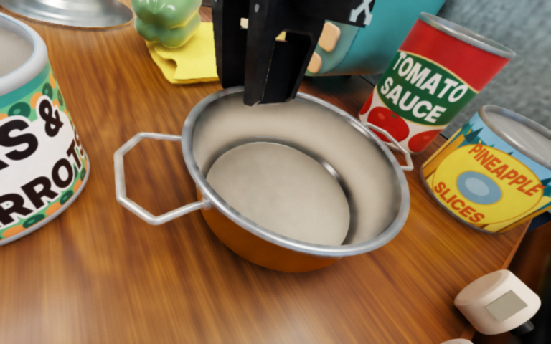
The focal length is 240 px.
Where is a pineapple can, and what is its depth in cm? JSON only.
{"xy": [504, 180], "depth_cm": 13.1}
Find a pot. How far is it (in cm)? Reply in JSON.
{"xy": [318, 192], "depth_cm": 13.4}
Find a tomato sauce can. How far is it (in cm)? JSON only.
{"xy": [434, 93], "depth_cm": 15.8}
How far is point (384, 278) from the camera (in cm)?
11.1
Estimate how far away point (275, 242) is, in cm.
6.8
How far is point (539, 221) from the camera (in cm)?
20.8
